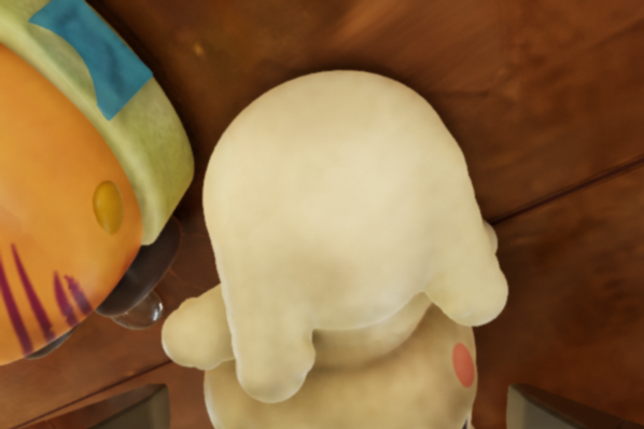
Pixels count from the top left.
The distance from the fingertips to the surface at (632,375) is 7.3 cm.
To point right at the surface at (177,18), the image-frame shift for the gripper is up.
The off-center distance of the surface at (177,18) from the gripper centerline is 3.3 cm to the left.
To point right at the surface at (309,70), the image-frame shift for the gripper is up.
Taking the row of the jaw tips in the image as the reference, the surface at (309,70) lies above it.
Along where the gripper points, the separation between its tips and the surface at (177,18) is 1.3 cm.
